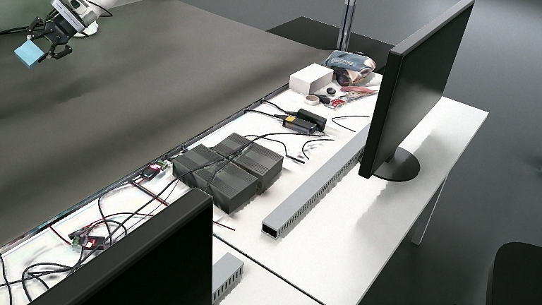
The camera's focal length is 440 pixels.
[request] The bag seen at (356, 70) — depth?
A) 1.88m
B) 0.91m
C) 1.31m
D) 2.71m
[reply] A)
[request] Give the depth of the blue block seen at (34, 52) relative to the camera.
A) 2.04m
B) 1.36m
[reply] B)
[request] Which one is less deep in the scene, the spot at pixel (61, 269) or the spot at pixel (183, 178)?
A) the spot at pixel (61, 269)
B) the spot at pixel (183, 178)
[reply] A)
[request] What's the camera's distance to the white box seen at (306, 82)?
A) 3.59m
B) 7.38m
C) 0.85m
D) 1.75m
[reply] D)
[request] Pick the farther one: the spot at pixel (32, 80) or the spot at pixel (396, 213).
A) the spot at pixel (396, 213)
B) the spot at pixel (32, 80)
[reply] B)
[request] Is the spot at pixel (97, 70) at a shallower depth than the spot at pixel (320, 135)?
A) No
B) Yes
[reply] A)
